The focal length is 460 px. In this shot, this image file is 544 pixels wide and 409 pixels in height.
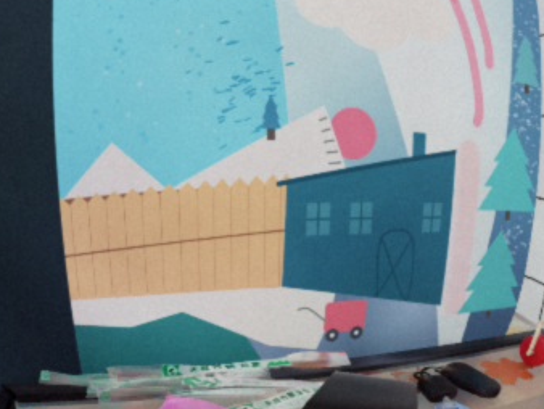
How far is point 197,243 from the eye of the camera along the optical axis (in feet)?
1.185

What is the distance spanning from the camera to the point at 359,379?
1.108 ft

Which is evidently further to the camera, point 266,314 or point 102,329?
point 266,314

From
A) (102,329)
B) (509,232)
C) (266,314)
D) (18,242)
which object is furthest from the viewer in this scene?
(509,232)

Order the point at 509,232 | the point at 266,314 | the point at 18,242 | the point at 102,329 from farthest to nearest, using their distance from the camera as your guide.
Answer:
1. the point at 509,232
2. the point at 266,314
3. the point at 102,329
4. the point at 18,242

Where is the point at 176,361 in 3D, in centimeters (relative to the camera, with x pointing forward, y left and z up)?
(37.1, 8.3, -13.5)

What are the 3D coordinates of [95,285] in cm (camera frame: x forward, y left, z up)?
(34.4, 14.2, -6.3)

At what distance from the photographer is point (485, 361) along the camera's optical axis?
0.411 meters

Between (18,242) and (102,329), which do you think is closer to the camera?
(18,242)

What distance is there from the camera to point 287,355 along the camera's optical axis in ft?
1.302

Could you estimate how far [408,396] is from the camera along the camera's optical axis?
0.304 m

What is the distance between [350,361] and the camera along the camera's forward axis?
39.7 centimetres

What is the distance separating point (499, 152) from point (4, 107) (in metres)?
0.449

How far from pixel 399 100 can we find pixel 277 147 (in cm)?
12.0

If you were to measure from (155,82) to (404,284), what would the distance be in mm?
284

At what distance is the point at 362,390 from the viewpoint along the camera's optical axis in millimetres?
309

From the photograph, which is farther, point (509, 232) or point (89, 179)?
point (509, 232)

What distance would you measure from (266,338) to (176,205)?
0.142 metres

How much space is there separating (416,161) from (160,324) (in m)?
0.267

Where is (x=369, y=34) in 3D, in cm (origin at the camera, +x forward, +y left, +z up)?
(37.2, -8.5, 14.8)

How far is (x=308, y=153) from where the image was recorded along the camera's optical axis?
0.374 m

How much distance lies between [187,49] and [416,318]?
322 mm

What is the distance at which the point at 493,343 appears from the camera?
43.9cm
